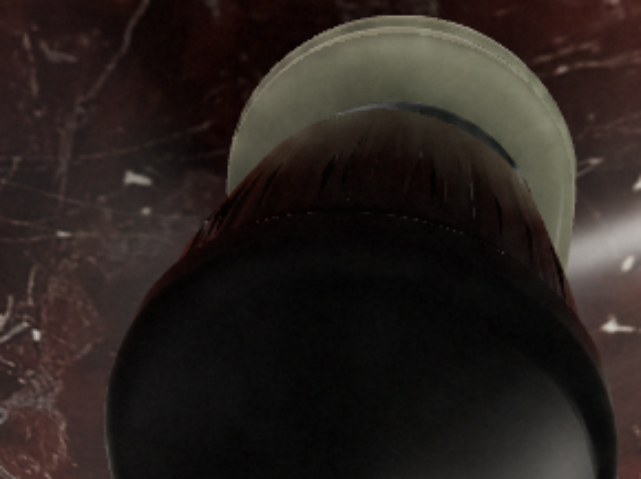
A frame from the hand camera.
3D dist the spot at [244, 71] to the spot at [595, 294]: 0.066 m
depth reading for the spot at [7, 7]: 0.099 m
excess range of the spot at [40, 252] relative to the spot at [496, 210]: 0.083 m
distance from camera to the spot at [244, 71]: 0.097 m
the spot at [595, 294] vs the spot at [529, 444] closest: The spot at [529, 444]
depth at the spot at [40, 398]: 0.134 m
